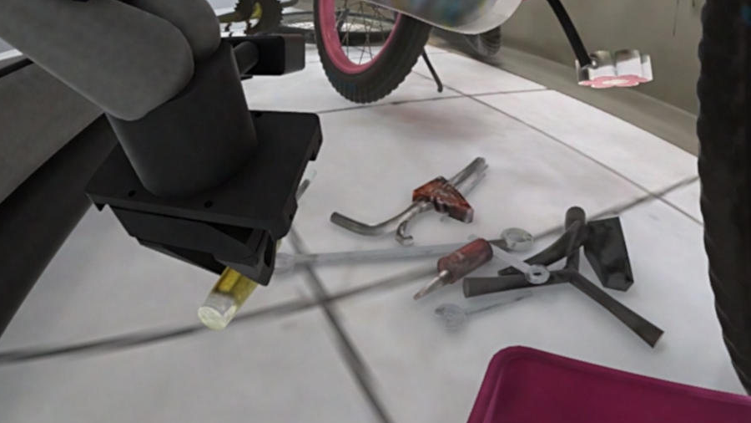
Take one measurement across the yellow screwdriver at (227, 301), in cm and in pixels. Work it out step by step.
Actual span ≈ 1.9 cm
Edge pixels: (211, 289), (239, 310)
Span in pixels = sqrt((239 - 211)^2 + (310 - 289)^2) = 35 px
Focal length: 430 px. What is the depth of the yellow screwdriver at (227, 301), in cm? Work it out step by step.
Distance = focal length * actual span / span in pixels = 430 * 1.9 / 35 = 23.3 cm
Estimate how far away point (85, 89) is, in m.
0.126
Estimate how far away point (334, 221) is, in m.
0.415
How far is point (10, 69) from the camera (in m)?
0.299
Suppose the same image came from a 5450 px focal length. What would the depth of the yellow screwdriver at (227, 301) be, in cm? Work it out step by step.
Distance = focal length * actual span / span in pixels = 5450 * 1.9 / 35 = 295.9 cm
